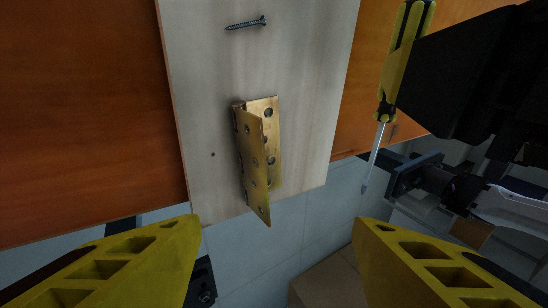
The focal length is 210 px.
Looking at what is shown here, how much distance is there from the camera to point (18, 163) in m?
0.141

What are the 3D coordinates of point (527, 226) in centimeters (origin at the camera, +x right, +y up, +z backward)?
(37.0, -10.7, -30.1)

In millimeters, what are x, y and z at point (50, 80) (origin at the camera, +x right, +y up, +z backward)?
(-144, 47, -133)

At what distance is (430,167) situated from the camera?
48.8cm

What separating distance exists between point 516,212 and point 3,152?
1.924ft

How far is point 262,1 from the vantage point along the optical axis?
14.6cm

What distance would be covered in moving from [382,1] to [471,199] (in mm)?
388

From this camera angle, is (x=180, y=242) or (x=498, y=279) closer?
(x=498, y=279)

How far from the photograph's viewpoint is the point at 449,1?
31.6 centimetres

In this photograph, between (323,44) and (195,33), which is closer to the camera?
(195,33)

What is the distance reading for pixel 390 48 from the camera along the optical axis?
0.495ft

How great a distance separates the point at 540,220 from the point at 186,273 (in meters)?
0.457

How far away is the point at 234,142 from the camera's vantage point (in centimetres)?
18.1

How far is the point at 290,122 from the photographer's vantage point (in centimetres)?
20.4

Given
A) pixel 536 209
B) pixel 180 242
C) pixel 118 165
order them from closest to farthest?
pixel 180 242 < pixel 118 165 < pixel 536 209

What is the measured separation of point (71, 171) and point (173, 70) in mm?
114

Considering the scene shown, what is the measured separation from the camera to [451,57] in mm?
101

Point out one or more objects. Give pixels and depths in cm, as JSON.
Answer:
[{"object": "brass door hinge", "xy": [256, 183], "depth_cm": 17.2}, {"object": "loose dark screw", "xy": [263, 22], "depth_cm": 14.6}]
